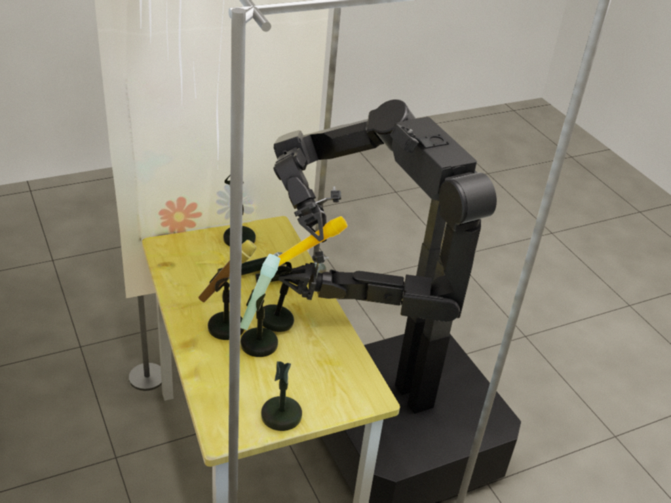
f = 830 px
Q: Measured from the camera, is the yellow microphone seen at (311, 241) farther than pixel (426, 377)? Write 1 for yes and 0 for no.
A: 0
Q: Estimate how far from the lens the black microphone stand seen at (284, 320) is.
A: 2.47 m
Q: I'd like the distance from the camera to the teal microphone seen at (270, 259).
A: 2.28 m
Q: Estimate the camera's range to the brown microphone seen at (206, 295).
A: 2.33 m
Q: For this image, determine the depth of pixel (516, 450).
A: 3.14 m
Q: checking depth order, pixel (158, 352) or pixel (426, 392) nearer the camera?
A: pixel (426, 392)
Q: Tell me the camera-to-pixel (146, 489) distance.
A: 2.87 m
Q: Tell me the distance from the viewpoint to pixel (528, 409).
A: 3.31 m
